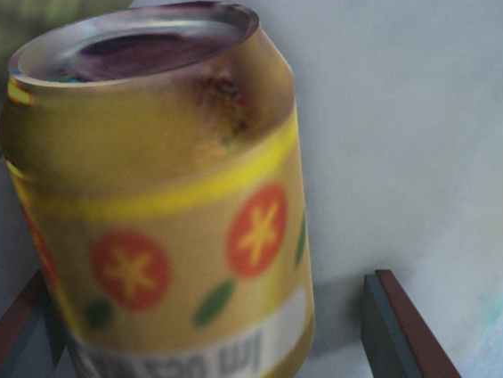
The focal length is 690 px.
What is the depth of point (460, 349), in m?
0.206
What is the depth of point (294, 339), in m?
0.165
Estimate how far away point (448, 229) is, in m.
0.179
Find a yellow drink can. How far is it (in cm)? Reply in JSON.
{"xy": [185, 148], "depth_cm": 12.7}
